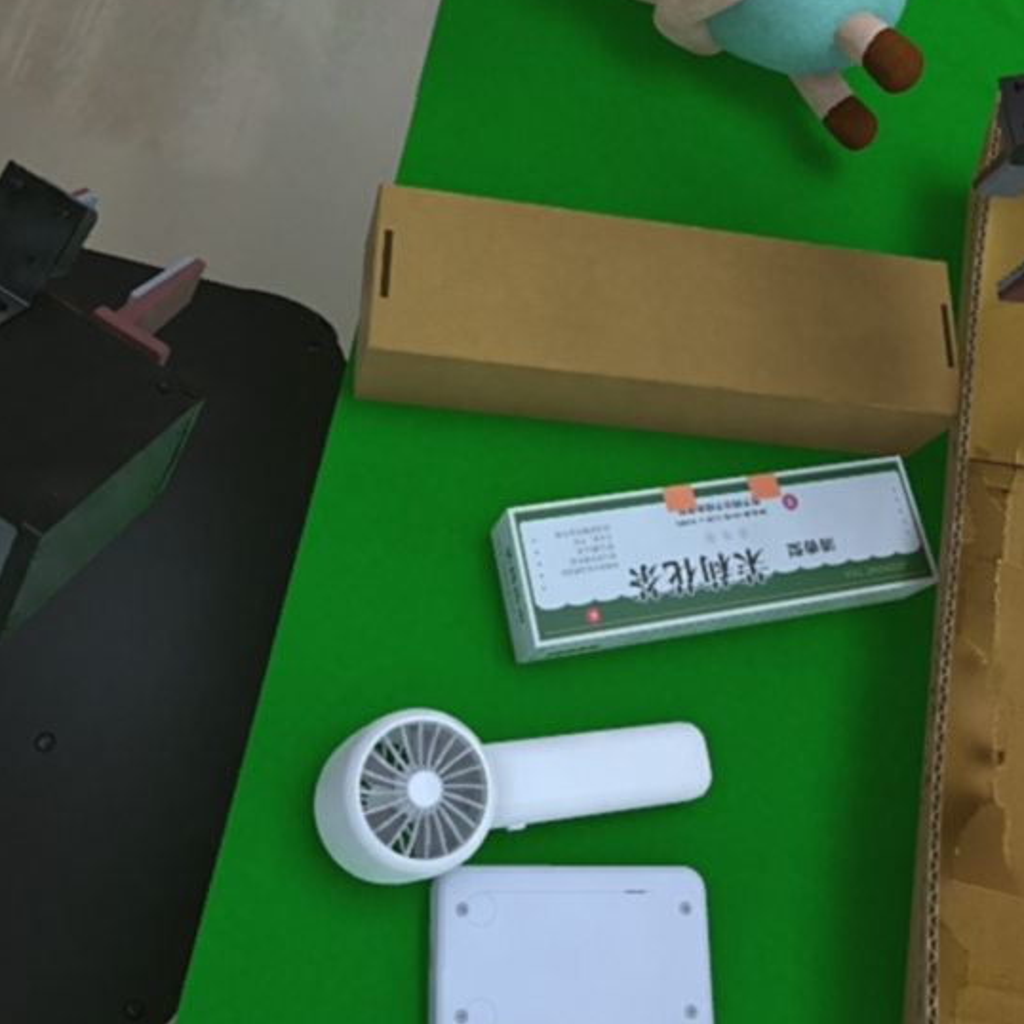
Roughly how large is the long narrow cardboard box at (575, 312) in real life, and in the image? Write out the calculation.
True span ~ 26.8 cm
Endpoints: (362, 290), (957, 354)
Apparent span = sqrt((957 - 362)**2 + (354 - 290)**2) = 598 px
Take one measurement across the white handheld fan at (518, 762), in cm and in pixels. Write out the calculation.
True span ~ 13.6 cm
Endpoints: (316, 823), (646, 725)
Apparent span = sqrt((646 - 316)**2 + (823 - 725)**2) = 344 px
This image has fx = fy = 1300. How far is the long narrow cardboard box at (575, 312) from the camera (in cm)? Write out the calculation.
Distance from the camera = focal length * true span / apparent span = 1300 * 26.8 / 598 = 58.3 cm
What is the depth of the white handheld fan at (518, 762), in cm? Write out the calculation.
Distance from the camera = focal length * true span / apparent span = 1300 * 13.6 / 344 = 51.4 cm
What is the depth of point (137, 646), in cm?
92.6
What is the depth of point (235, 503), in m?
0.981
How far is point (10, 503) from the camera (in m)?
0.327
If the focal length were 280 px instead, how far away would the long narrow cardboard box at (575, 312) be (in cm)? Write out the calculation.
Distance from the camera = focal length * true span / apparent span = 280 * 26.8 / 598 = 12.5 cm
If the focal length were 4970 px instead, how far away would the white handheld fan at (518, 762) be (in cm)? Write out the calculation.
Distance from the camera = focal length * true span / apparent span = 4970 * 13.6 / 344 = 196.5 cm
